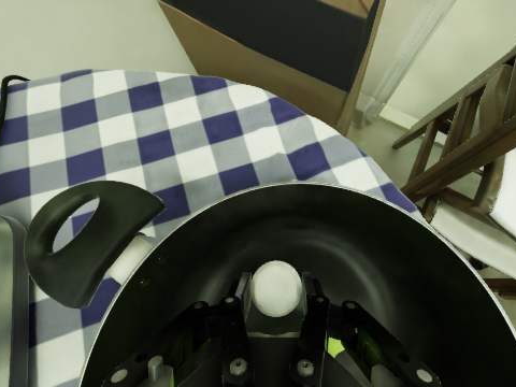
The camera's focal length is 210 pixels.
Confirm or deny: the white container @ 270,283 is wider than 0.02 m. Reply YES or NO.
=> YES
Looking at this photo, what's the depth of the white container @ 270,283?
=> Somewhere near 0.144 m.
